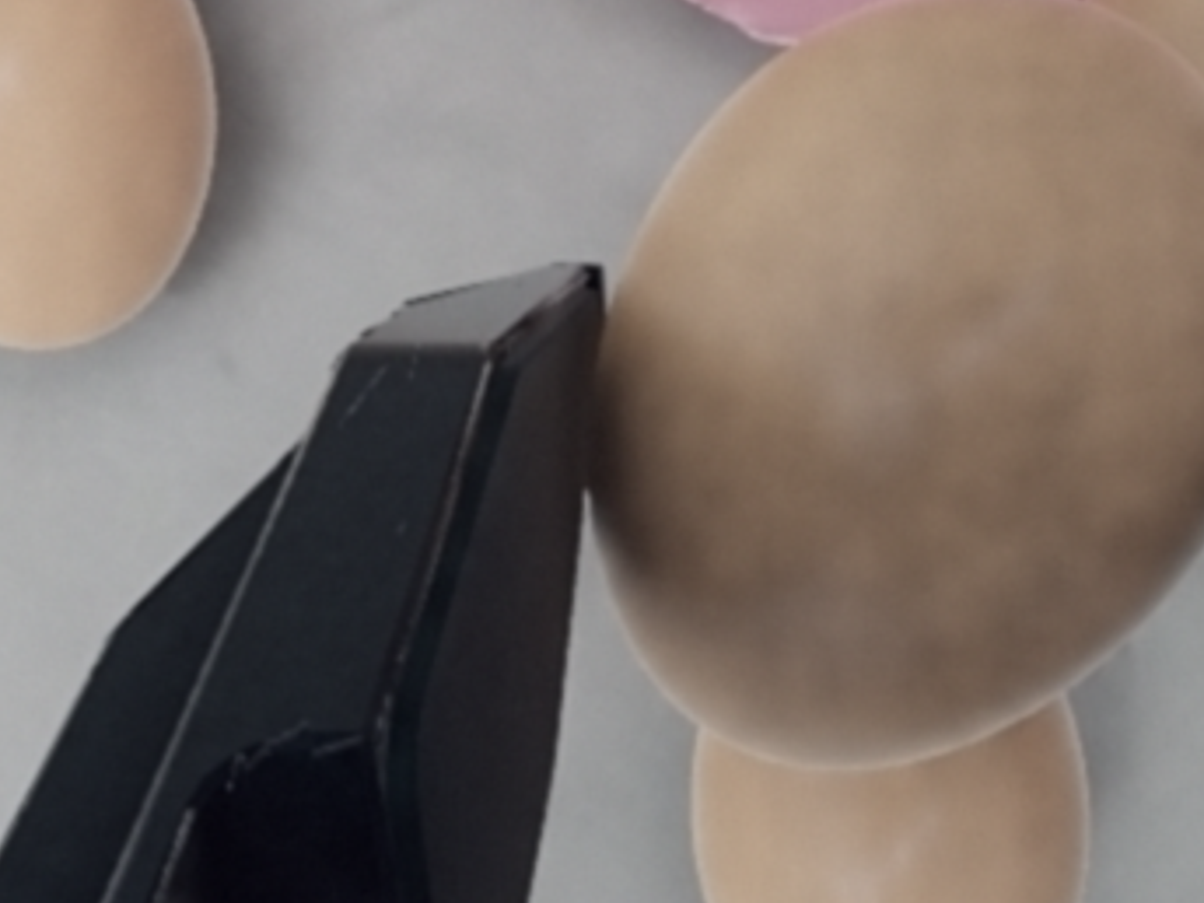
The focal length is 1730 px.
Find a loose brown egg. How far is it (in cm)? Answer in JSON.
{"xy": [876, 278], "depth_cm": 8.9}
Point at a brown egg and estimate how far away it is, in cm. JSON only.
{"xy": [50, 47], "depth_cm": 16.4}
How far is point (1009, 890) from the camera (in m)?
0.156
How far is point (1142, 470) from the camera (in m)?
0.091
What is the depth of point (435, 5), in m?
0.200
